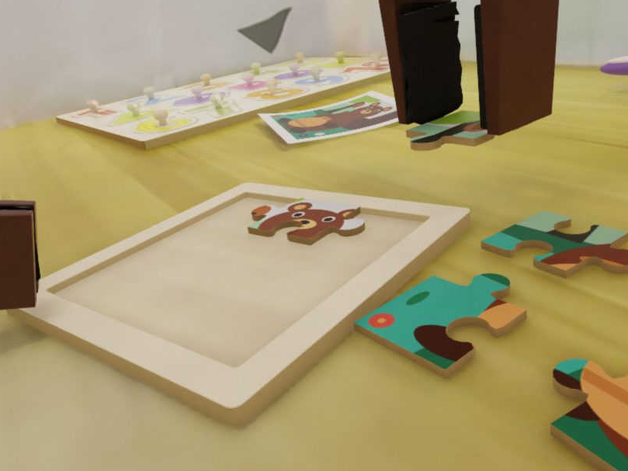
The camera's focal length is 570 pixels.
depth reading for the pale wooden puzzle board at pixel (228, 286)	6.7 in
depth at the surface at (373, 105)	14.8 in
depth margin the surface at (145, 321) over the surface at (438, 330)	1.1 in
distance from camera to the surface at (375, 251)	6.9 in
camera distance the surface at (426, 207) minus the surface at (470, 311)	2.3 in
spatial distance the surface at (145, 321) to the pale wooden puzzle board at pixel (228, 286)	1.0 in
Euclidean the surface at (373, 105)–the surface at (470, 311)	10.3 in
3D dist the surface at (375, 251) to the surface at (436, 207)	1.2 in
